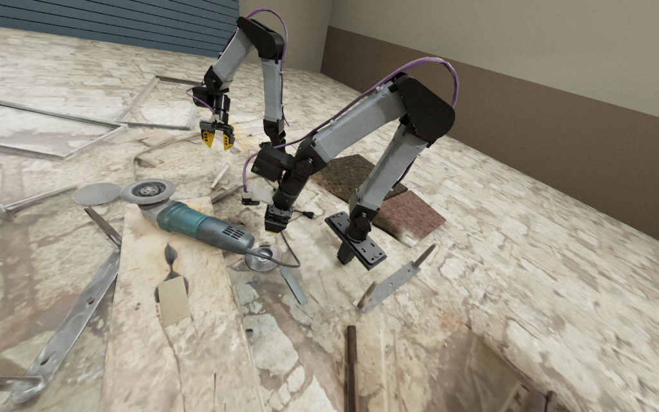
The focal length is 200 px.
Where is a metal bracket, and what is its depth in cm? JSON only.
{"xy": [412, 267], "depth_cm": 73.1}
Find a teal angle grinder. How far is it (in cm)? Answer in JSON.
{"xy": [228, 240], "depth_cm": 43.0}
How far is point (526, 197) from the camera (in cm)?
147.0
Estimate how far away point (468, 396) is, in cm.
48.1
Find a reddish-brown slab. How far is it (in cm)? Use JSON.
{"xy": [415, 222], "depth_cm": 91.6}
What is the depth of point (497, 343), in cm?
59.5
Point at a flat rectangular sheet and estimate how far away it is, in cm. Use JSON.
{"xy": [174, 310], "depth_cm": 35.2}
